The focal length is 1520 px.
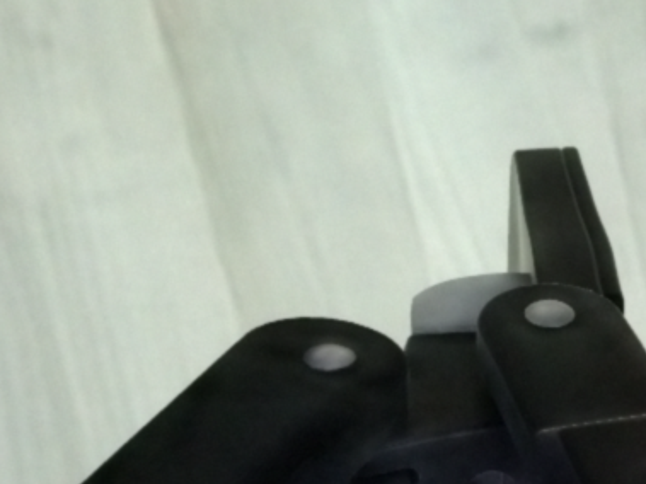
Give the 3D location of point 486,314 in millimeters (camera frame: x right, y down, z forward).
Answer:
(13, 6, 125)

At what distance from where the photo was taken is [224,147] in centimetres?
30.6

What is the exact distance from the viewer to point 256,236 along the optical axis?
0.309m

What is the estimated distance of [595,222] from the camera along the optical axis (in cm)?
14.9

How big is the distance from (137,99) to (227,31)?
2.5cm

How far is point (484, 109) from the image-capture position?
0.941ft

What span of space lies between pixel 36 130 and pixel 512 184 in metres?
0.172

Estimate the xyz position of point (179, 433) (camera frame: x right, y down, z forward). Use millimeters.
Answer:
(-10, 14, 111)

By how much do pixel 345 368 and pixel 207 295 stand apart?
0.652 ft

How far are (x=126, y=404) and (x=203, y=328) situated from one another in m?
0.026

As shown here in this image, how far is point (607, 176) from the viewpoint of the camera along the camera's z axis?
0.928 feet

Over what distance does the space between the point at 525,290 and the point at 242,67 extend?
7.06 inches

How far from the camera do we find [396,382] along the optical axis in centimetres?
11.9

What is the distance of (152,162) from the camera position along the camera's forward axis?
31.2cm

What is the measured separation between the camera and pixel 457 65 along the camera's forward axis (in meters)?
0.286

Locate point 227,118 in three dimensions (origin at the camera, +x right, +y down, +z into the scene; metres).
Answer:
(-0.019, -0.025, 0.304)

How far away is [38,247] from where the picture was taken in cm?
32.6
